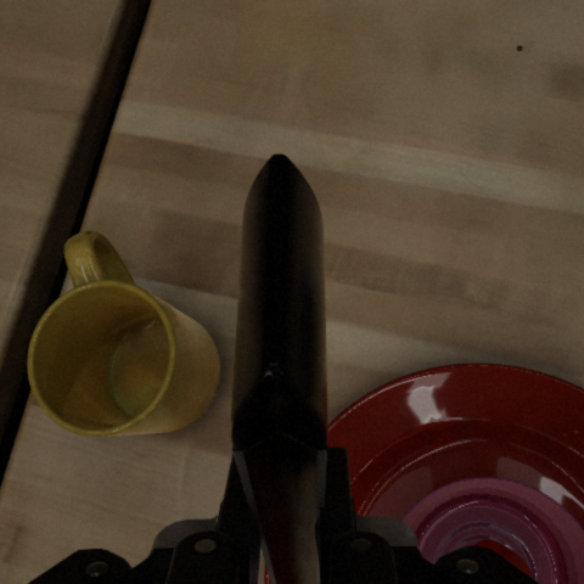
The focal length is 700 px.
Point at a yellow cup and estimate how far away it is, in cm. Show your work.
Location: (78, 357)
Opposite edges: (52, 304), (184, 426)
Span in the image = √((184 - 52)² + (426 - 304)²) = 180 px
True span ≈ 11.3 cm
Depth = focal length × true span / span in the image = 700 × 11.3 / 180 = 43.9 cm
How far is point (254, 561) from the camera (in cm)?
14.8
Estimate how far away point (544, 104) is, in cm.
48.1
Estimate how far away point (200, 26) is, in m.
0.535
